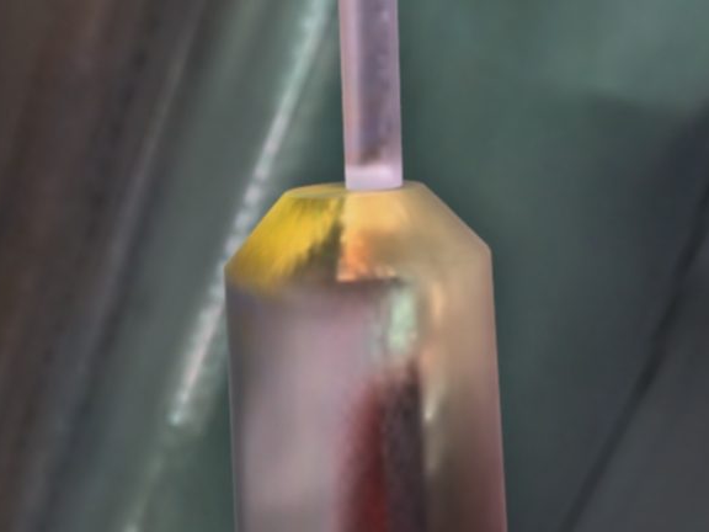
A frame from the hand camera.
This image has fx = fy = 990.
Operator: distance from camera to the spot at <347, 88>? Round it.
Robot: Approximately 9 cm.
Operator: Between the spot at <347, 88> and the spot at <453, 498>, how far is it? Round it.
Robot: Approximately 4 cm.
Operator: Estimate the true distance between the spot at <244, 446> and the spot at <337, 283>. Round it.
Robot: Approximately 2 cm.
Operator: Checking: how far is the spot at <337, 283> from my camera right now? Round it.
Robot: Approximately 8 cm.
